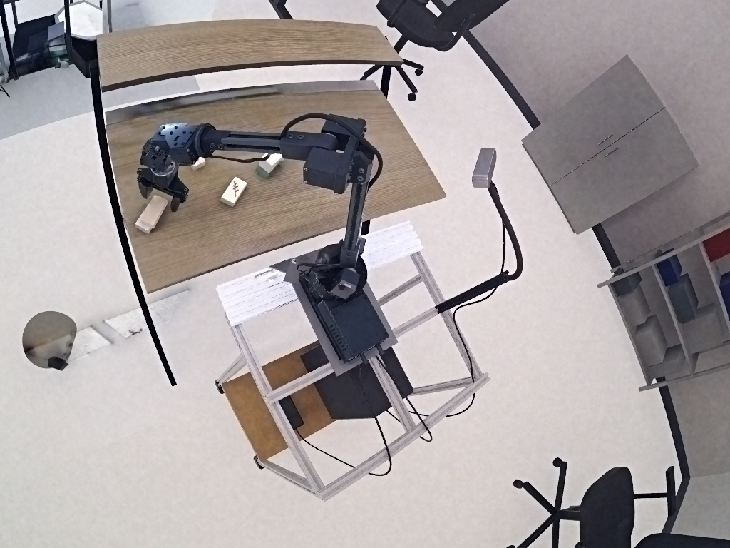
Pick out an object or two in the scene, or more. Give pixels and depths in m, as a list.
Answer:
- light wooden block (147, 219): 0.609 m

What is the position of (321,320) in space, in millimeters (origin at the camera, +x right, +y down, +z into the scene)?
(-82, 87, 709)

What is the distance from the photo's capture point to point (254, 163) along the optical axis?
79.0 centimetres

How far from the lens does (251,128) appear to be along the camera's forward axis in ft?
2.690

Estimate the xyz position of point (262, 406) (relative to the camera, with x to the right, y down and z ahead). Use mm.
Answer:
(-326, 421, 1128)

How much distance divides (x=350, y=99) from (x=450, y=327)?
69.0 centimetres

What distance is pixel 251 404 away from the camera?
1114 mm

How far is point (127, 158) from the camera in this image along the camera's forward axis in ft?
2.145

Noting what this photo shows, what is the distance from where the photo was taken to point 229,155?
76.8 cm

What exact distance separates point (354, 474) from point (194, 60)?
35.21 inches

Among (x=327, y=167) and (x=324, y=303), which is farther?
(x=324, y=303)

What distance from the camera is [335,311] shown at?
0.685 metres

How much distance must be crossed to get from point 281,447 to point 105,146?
3.249 feet

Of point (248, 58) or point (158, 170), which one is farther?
point (248, 58)

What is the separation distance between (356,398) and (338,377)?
8.4cm

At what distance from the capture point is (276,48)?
0.768m

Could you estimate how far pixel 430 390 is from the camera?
3.508ft

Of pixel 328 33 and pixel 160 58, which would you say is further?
pixel 328 33
